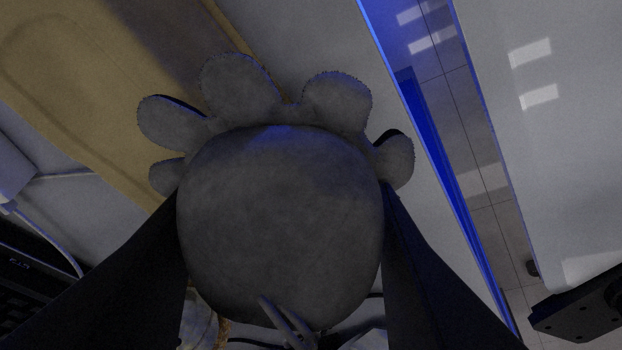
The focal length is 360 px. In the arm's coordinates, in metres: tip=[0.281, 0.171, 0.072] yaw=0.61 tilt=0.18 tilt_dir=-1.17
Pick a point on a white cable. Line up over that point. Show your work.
White cable: pixel (76, 268)
Spot straight below the gripper: (309, 58)
Gap right in the picture ≈ -0.198 m
Gap up in the picture ≈ -0.182 m
Picture right, in the arm's axes = (cos(yaw), sin(yaw)) = (cos(0.61), sin(0.61)) = (0.820, 0.573)
Picture up, in the arm's axes = (-sin(yaw), cos(yaw)) = (-0.573, 0.820)
Move = gap right · picture right + gap up · picture up = -0.198 · (0.820, 0.573) + (-0.182) · (-0.573, 0.820) = (-0.058, -0.263) m
Goal = tip + move = (0.281, 0.171) + (-0.058, -0.263) = (0.223, -0.092) m
Distance to move = √((-0.058)² + (-0.263)²) = 0.269 m
Lined up already (within 0.02 m)? 0.269 ≥ 0.02, so no
